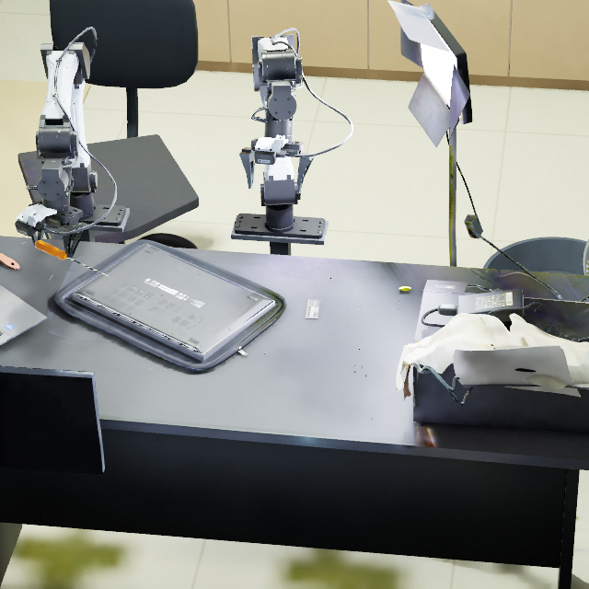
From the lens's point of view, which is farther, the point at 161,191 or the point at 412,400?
the point at 161,191

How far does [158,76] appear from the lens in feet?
18.110

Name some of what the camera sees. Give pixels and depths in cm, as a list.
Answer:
- black power adapter [497, 299]: 409.3 cm
- light tripod [452, 199]: 445.9 cm
- orange handled screwdriver [51, 251]: 442.1 cm
- studio light panel [434, 41]: 415.3 cm

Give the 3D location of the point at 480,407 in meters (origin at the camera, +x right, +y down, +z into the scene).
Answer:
(0.365, 0.221, 4.053)

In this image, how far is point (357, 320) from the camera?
4370 millimetres

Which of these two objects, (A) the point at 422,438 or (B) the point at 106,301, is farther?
(B) the point at 106,301

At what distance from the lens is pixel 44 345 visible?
4327mm

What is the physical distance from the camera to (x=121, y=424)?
4.127 m

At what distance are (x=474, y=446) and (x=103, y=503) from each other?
0.808 meters

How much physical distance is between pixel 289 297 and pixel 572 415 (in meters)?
0.725

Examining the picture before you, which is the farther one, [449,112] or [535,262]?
[535,262]

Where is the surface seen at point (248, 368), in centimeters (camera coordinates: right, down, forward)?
(-9.6, 15.2, 424.7)

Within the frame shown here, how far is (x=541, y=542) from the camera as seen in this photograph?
418.7cm

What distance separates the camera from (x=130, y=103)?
5.627m

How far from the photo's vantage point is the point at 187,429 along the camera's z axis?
4106 mm

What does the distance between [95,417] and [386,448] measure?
57.3 cm

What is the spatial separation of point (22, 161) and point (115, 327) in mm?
1293

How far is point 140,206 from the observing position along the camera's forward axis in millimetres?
5341
